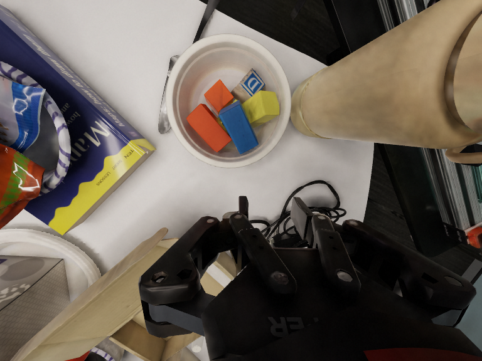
> Give me the in-plane correction for aiming the gripper at the orange block located at x=216, y=96.
About 5.7 centimeters to the left and 10.8 centimeters up.
> Does the ray from the fingers go within 4 centimeters of the yellow block located at x=257, y=109? (Y/N)
N
> How far away from the fingertips is the plain blue block located at x=246, y=140?
Around 10.7 centimeters, I'd say.
> Right or left: which way to slide the gripper toward point x=58, y=217?
It's left for point x=58, y=217.
> How far do you have to raise or lower the gripper, in its own frame, to point straight at point x=58, y=217?
Estimate: 5.7 centimeters down.
